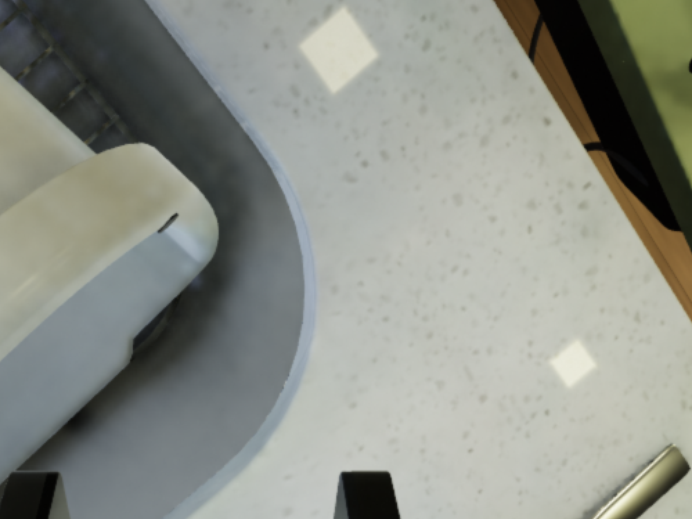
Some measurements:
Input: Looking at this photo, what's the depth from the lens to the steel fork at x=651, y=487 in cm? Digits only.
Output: 35.6
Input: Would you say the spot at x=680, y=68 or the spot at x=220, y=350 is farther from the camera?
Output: spot at x=680, y=68
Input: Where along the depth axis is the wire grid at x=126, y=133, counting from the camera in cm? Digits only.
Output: 47.9
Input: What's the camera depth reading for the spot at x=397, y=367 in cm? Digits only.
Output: 31.7
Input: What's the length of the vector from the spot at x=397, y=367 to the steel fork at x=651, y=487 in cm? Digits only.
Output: 13.4
